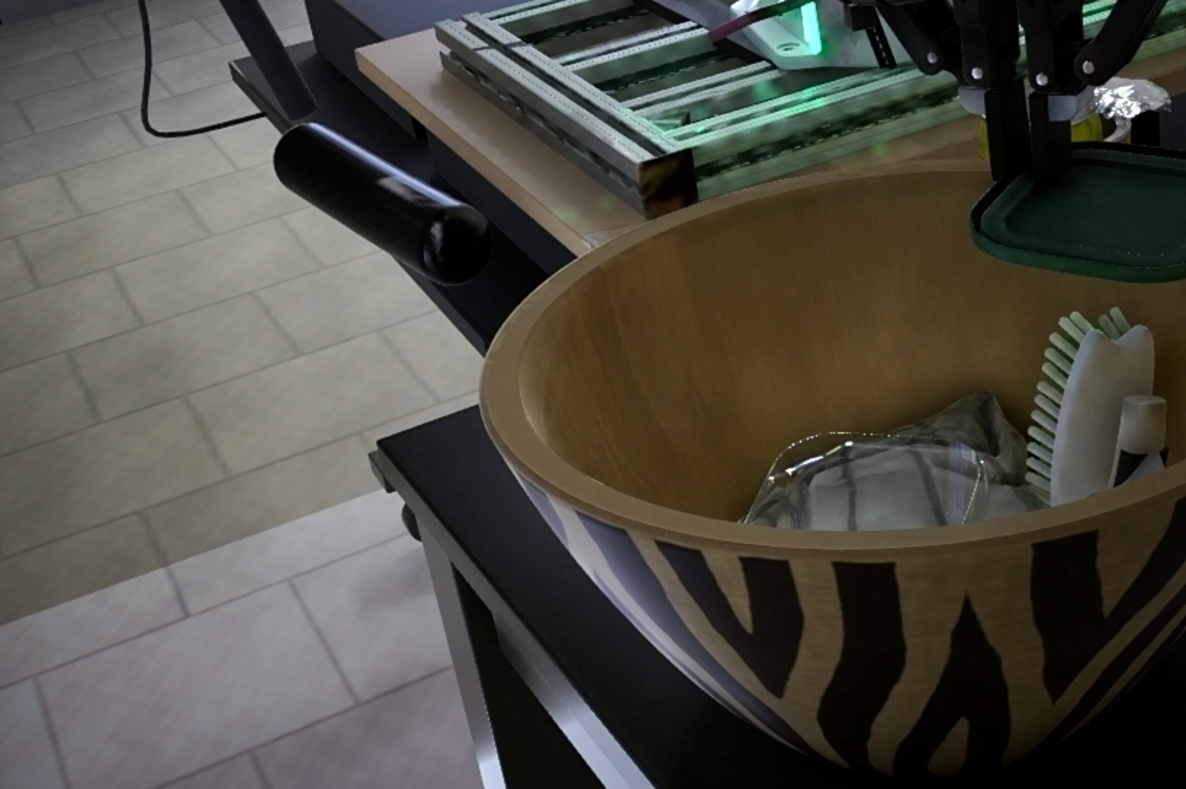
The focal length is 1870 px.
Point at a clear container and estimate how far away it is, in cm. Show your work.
Location: (781, 501)
Opposite edges: (765, 481), (992, 478)
Size in the image = sqrt((992 - 765)^2 + (481 - 478)^2) = 227 px
Real size: about 8.8 cm
Distance from the camera = focal length * real size / size in the image = 1870 * 8.8 / 227 = 72.5 cm
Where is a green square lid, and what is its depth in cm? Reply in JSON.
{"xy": [1179, 208], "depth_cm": 68.1}
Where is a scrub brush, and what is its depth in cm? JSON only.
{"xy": [1079, 425], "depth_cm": 73.5}
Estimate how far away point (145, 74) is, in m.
1.288
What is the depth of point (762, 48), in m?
1.375
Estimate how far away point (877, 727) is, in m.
0.633
